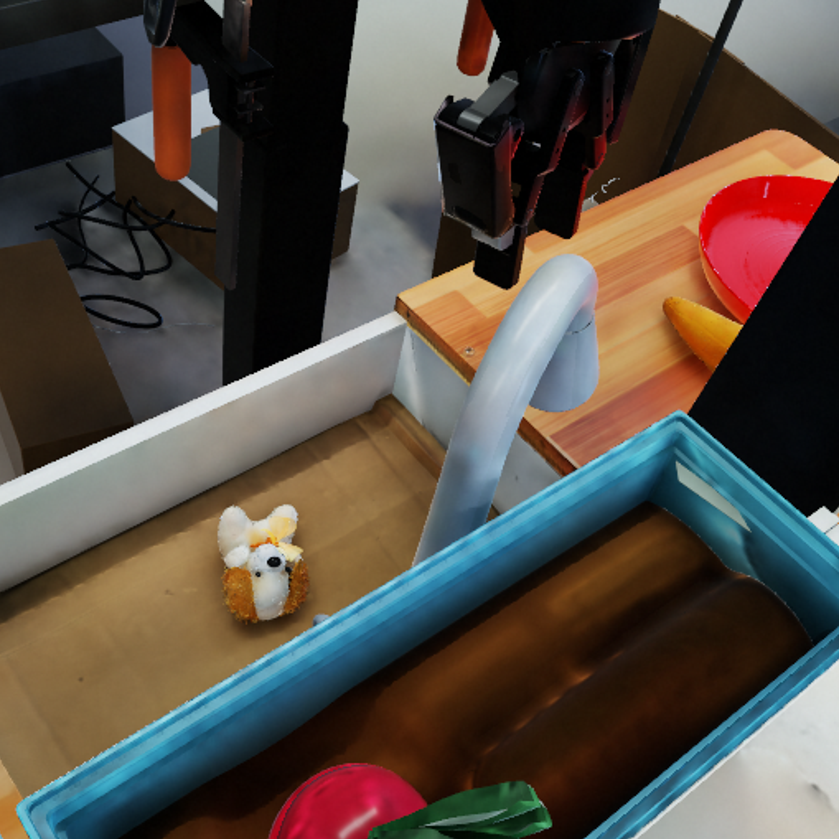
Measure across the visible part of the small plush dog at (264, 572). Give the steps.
Real size ~ 5.7 cm
Opposite edges: (261, 520), (267, 619)
Apparent size = sqrt((267 - 261)**2 + (619 - 520)**2) = 99 px
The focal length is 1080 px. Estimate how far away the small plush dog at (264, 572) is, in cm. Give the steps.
Distance = focal length * real size / apparent size = 1080 * 5.7 / 99 = 62.2 cm
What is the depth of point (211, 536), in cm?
63.3
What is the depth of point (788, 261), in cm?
42.9
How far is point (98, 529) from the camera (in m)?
0.610
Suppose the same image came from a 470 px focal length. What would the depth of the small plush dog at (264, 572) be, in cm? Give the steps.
Distance = focal length * real size / apparent size = 470 * 5.7 / 99 = 27.1 cm
